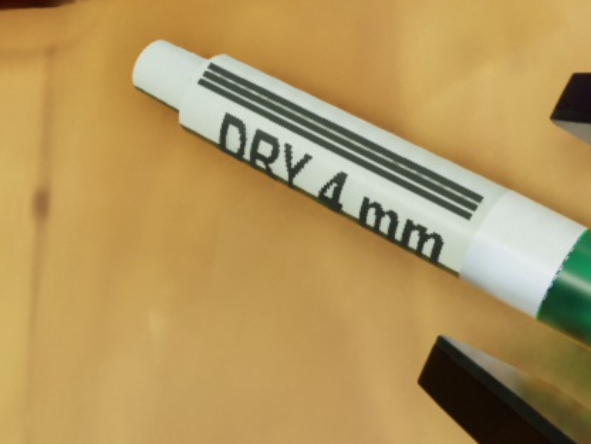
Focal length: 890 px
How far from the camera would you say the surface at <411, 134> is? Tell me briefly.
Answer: Roughly 167 mm.
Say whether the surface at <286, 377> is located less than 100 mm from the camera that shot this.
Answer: no
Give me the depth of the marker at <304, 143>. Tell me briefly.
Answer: 153 mm.
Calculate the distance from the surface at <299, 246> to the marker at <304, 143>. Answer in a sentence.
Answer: It's about 24 mm.
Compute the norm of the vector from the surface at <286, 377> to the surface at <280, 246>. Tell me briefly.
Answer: roughly 25 mm
